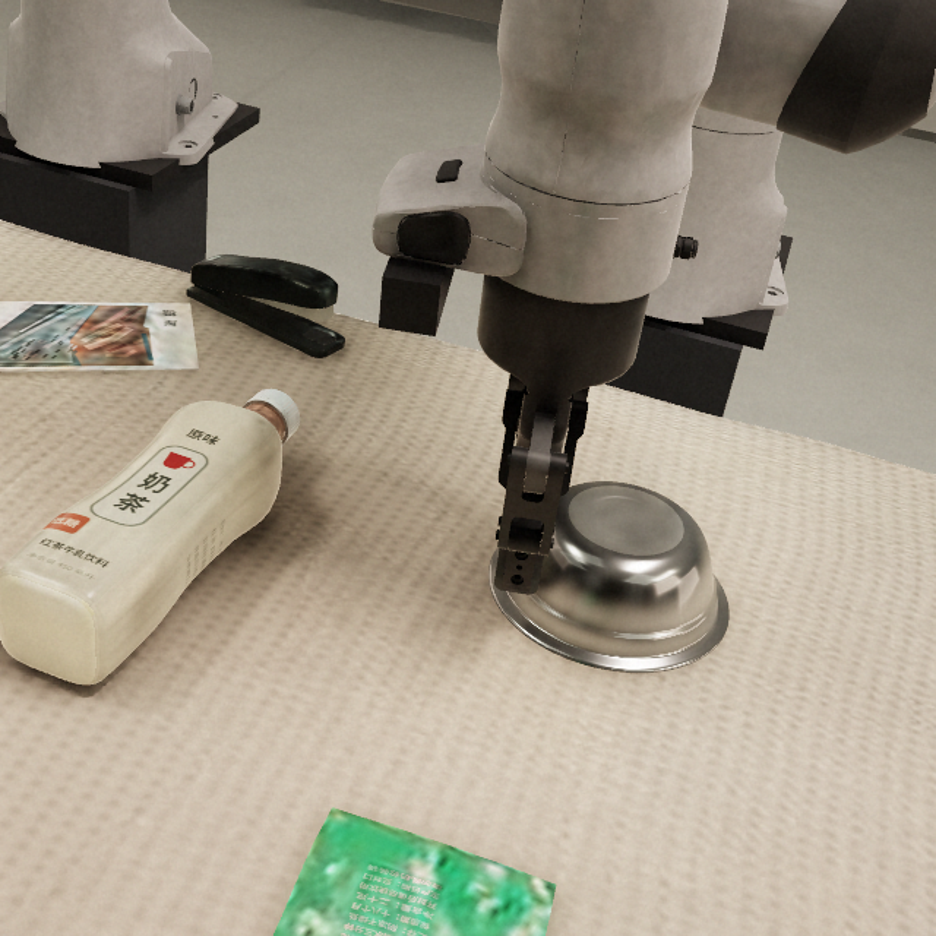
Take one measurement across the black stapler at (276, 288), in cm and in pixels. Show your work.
True span ~ 5.1 cm
Opposite edges: (256, 330), (290, 261)
Span in pixels = sqrt((290 - 256)**2 + (330 - 261)**2) = 77 px
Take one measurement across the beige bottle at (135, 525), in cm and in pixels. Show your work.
True span ~ 6.3 cm
Opposite edges: (98, 488), (191, 581)
Span in pixels = sqrt((191 - 98)**2 + (581 - 488)**2) = 132 px
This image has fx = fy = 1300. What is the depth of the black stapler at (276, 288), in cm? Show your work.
Depth = focal length * true span / span in pixels = 1300 * 5.1 / 77 = 86.1 cm
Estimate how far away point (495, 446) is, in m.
0.80
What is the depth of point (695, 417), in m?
0.86
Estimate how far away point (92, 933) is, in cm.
47.9
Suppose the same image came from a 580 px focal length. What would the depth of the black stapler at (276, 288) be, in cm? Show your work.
Depth = focal length * true span / span in pixels = 580 * 5.1 / 77 = 38.4 cm
